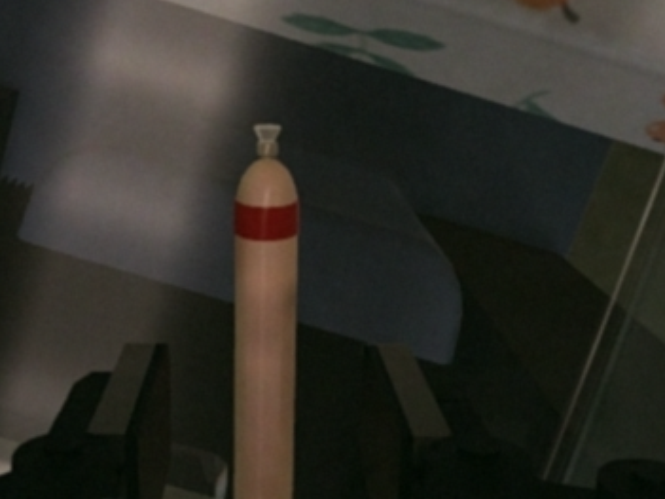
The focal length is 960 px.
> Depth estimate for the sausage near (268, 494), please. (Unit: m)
0.174m
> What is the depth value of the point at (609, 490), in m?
0.109m
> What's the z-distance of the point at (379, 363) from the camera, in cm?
14.6cm
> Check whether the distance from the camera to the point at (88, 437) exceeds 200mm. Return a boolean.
false
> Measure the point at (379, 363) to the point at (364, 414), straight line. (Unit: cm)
1.4cm
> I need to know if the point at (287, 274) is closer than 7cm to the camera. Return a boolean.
false
